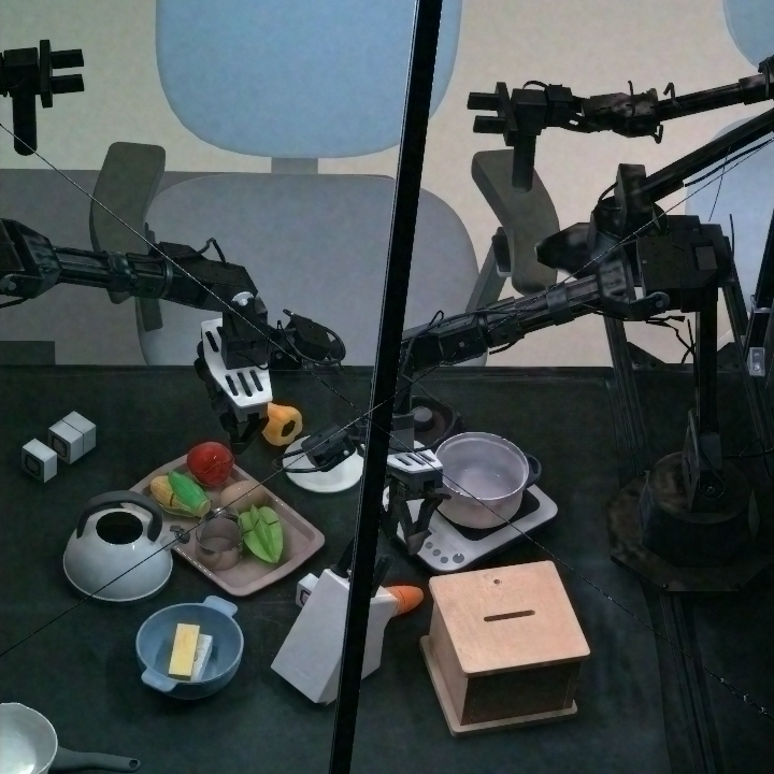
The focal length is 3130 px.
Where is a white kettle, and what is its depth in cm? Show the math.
Position in the image: (115, 543)
Opposite edges: (96, 602), (149, 497)
Size in pixels = √((149 - 96)² + (602 - 497)²) = 118 px
Actual size ≈ 13.8 cm
Distance from the camera = focal length · actual size / size in pixels = 3130 · 13.8 / 118 = 366.1 cm
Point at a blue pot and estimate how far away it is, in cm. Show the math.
Position in the image: (154, 661)
Opposite edges: (137, 660), (242, 639)
Size in pixels = √((242 - 137)² + (660 - 639)²) = 107 px
Actual size ≈ 12.2 cm
Distance from the camera = focal length · actual size / size in pixels = 3130 · 12.2 / 107 = 356.9 cm
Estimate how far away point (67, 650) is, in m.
3.52
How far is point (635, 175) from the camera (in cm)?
408.8
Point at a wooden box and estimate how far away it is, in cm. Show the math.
Position in the image: (505, 667)
Opposite edges: (491, 568), (517, 727)
Size in pixels = √((517 - 491)² + (727 - 568)²) = 161 px
Actual size ≈ 18.2 cm
Distance from the camera = focal length · actual size / size in pixels = 3130 · 18.2 / 161 = 353.8 cm
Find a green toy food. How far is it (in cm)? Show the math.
Position in the image: (263, 527)
Opposite edges: (250, 508), (277, 562)
Size in pixels = √((277 - 250)² + (562 - 508)²) = 60 px
Actual size ≈ 7.3 cm
Distance from the camera = focal length · actual size / size in pixels = 3130 · 7.3 / 60 = 380.8 cm
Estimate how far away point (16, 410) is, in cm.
379.2
